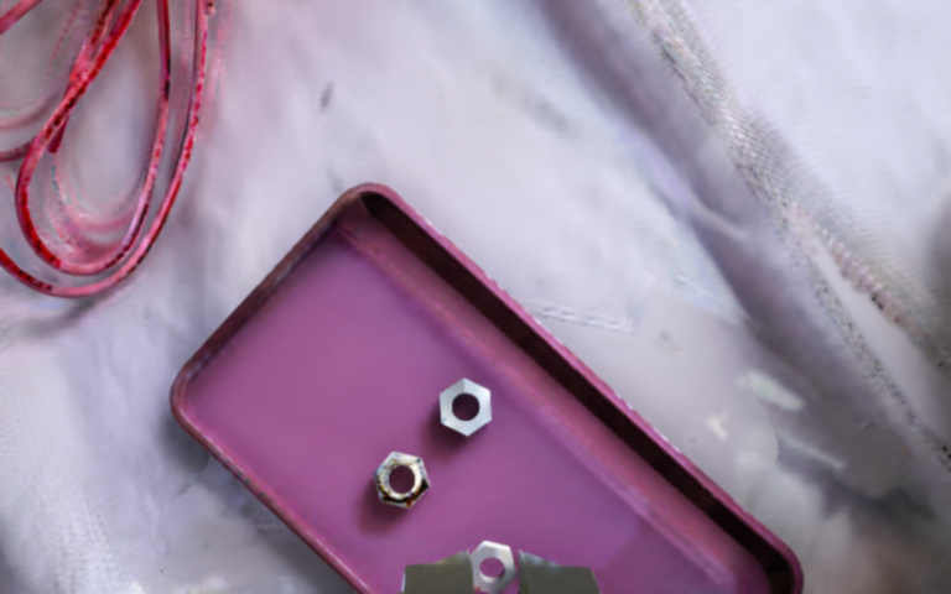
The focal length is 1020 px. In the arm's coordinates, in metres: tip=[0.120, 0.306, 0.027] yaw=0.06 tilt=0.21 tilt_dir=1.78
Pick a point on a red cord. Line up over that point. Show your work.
Red cord: at (78, 88)
Going straight down, the gripper lands at: (490, 544)
Gap right in the picture: about -0.108 m
Gap up in the picture: about 0.117 m
Picture right, in the arm's axes = (cos(yaw), sin(yaw)) = (cos(0.06), sin(0.06)) = (0.998, 0.060)
Picture up, in the arm's axes = (-sin(yaw), cos(yaw)) = (-0.060, 0.998)
Move = gap right * picture right + gap up * picture up = -0.108 * (0.998, 0.060) + 0.117 * (-0.060, 0.998) = (-0.115, 0.110) m
Target = tip + move = (0.120, 0.306) + (-0.115, 0.110) = (0.005, 0.416) m
Distance to move = sqrt((-0.115)^2 + 0.110^2) = 0.159 m
Lined up to begin with (within 0.02 m)? 0.159 >= 0.02, so no
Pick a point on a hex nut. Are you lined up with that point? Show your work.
Hex nut: at (471, 389)
Going straight down, the gripper lands at: (490, 544)
Gap right in the picture: about -0.006 m
Gap up in the picture: about 0.040 m
Picture right, in the arm's axes = (cos(yaw), sin(yaw)) = (cos(0.06), sin(0.06)) = (0.998, 0.060)
Picture up, in the arm's axes = (-sin(yaw), cos(yaw)) = (-0.060, 0.998)
Move = gap right * picture right + gap up * picture up = -0.006 * (0.998, 0.060) + 0.040 * (-0.060, 0.998) = (-0.008, 0.040) m
Target = tip + move = (0.120, 0.306) + (-0.008, 0.040) = (0.112, 0.346) m
Distance to move = sqrt((-0.008)^2 + 0.040^2) = 0.041 m
Lined up (within 0.02 m)? 0.041 >= 0.02, so no
